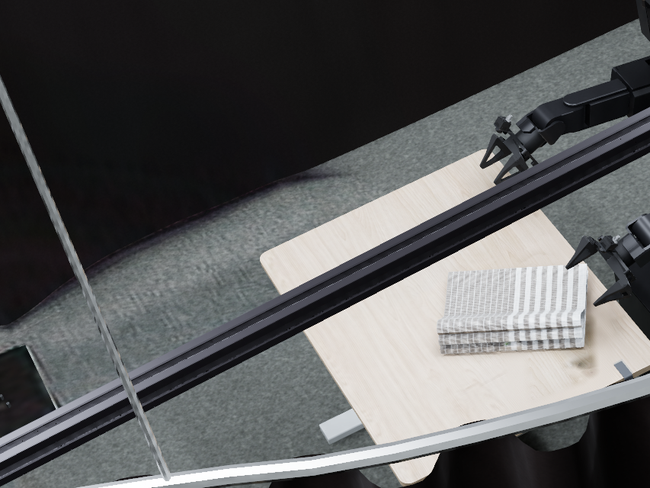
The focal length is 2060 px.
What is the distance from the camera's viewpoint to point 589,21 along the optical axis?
19.436 feet

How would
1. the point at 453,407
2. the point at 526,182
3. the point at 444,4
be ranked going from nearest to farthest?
the point at 526,182
the point at 453,407
the point at 444,4

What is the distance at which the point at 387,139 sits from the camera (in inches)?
230.11

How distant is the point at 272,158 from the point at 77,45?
69.4 cm

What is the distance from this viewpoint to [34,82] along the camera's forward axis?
5384 millimetres

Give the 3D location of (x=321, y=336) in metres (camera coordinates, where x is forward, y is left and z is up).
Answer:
(4.472, 0.008, -0.201)

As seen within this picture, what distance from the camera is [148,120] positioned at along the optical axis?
561.2cm

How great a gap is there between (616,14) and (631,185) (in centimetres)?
67.6

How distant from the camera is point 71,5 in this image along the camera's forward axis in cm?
532.7

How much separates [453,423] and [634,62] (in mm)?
973

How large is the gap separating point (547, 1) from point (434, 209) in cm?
136.7

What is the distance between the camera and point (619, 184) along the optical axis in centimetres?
551.1

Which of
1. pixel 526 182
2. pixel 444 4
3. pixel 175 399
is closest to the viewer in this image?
pixel 526 182

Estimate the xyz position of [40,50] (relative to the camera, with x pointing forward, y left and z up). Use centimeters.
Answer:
(535.7, 74.1, 50.2)

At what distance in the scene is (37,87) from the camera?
5397mm

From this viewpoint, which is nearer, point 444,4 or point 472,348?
point 472,348

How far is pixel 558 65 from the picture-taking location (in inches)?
232.69

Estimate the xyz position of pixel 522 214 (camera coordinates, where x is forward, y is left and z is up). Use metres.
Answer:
(2.718, -0.261, 0.039)

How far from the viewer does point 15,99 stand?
5.338 meters

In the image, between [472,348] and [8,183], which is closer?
[472,348]

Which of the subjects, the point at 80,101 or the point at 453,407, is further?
the point at 80,101

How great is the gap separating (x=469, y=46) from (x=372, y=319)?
5.101 feet

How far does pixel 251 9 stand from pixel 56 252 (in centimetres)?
85.8
